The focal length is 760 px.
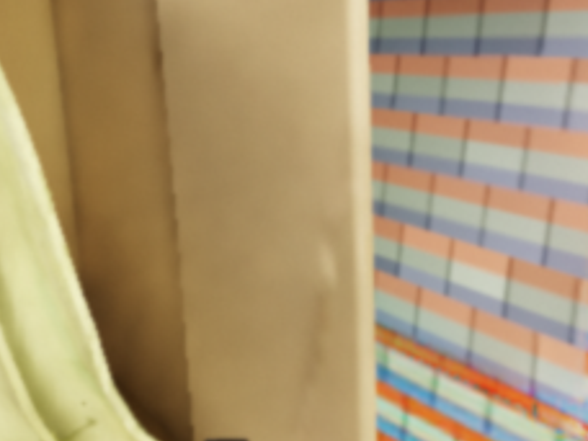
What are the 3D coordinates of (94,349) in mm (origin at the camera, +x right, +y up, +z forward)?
(-22, -14, 81)

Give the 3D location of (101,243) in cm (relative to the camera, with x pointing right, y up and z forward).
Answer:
(-12.6, -1.5, 48.0)

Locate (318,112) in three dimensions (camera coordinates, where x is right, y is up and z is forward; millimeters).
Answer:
(7, 37, 261)

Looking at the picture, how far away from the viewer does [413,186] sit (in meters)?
0.542

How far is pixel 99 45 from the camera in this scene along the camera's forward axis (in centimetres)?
42.1

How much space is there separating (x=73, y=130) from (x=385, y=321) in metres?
0.263

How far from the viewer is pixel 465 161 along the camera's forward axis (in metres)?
0.507

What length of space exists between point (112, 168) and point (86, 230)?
0.078m

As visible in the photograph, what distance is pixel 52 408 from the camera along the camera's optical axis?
0.099 metres

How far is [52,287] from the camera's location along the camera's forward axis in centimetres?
8.3

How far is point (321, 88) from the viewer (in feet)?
0.844

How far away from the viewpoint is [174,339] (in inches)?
16.20

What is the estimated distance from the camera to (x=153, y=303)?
0.426 m

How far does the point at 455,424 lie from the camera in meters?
0.533
